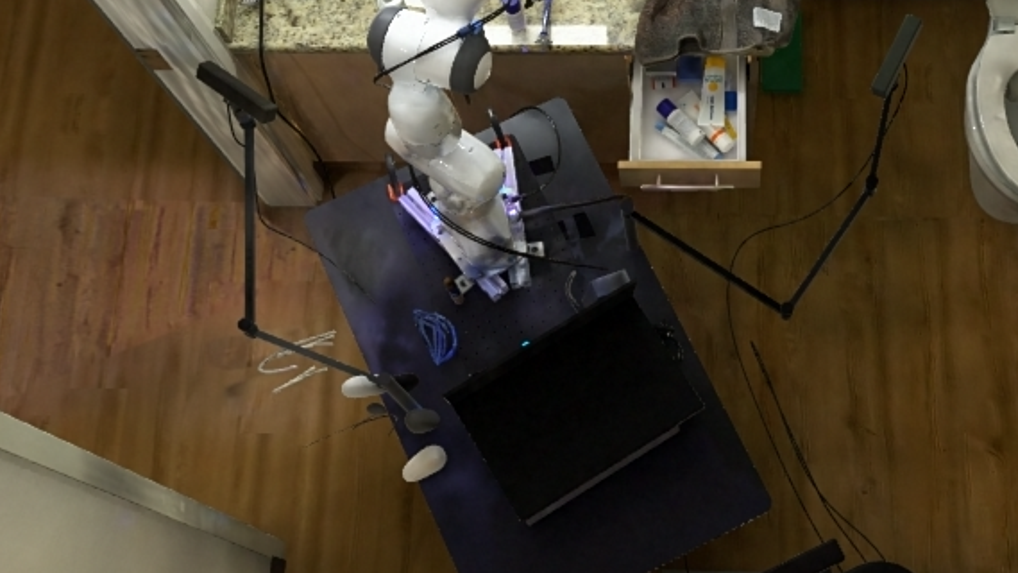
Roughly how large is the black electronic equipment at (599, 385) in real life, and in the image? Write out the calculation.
Actual size ≈ 41.8 cm
Edge pixels: (483, 458), (665, 345)
Apparent size = √((665 − 483)² + (458 − 345)²) = 214 px
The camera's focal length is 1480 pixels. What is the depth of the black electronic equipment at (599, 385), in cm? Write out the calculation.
Depth = focal length × actual size / apparent size = 1480 × 41.8 / 214 = 289.1 cm
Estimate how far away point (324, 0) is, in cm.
322.8
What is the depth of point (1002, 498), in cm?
367.3
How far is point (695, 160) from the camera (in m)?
3.167
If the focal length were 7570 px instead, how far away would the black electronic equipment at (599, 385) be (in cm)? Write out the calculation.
Depth = focal length × actual size / apparent size = 7570 × 41.8 / 214 = 1478.6 cm
